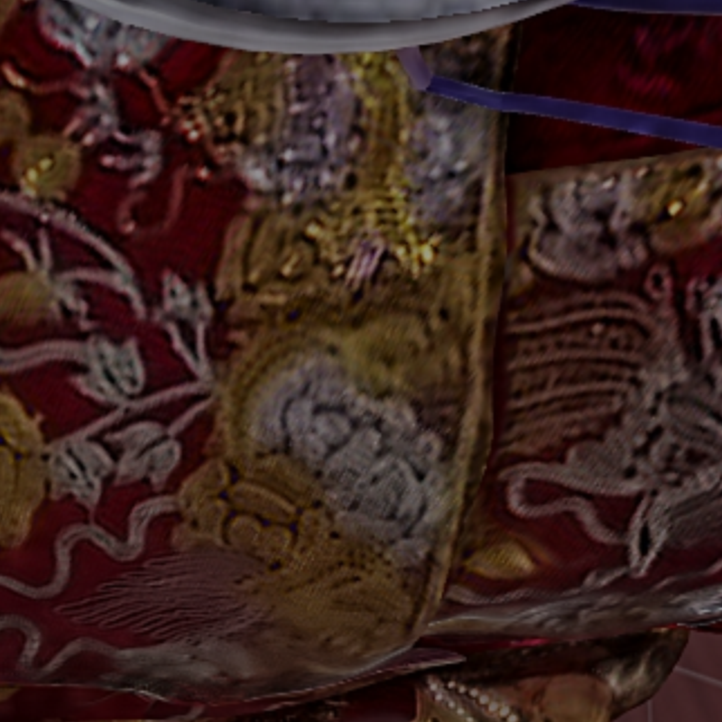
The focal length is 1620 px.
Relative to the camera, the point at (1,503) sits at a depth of 404mm.
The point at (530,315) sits 450mm from the camera.
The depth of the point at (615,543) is 476mm.
